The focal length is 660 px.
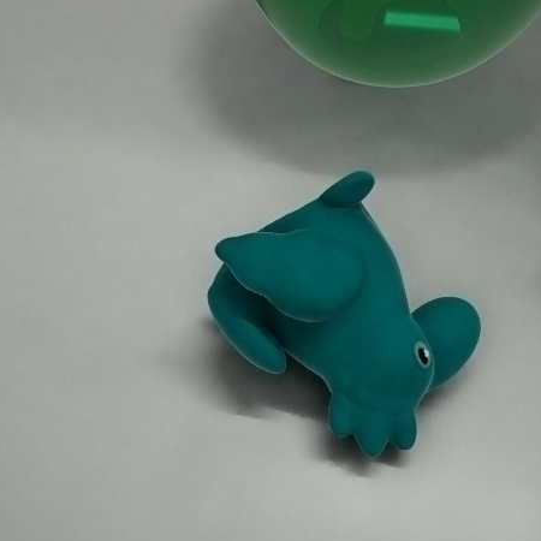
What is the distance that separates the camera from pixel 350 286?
0.17m

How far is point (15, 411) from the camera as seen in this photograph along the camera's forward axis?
21.0 centimetres

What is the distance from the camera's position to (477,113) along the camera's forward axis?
269 millimetres

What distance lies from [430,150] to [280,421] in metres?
0.12

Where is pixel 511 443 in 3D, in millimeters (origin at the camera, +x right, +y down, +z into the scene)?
(71, 50, 195)

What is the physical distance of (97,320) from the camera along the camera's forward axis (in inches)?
8.90

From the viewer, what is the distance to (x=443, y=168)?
9.99 inches

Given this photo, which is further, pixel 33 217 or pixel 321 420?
pixel 33 217

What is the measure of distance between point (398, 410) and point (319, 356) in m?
0.03

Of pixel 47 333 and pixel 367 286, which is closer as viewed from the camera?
pixel 367 286

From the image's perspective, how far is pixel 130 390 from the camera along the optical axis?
211mm

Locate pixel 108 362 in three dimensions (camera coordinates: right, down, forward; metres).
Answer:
(-0.053, 0.030, 0.217)

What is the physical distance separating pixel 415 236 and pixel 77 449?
0.13 metres

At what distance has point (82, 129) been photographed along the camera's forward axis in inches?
10.94

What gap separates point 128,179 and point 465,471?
0.531 ft

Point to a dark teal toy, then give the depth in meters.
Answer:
[278,273], 0.171 meters

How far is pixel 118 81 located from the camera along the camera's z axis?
293 millimetres

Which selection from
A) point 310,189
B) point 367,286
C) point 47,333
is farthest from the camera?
point 310,189
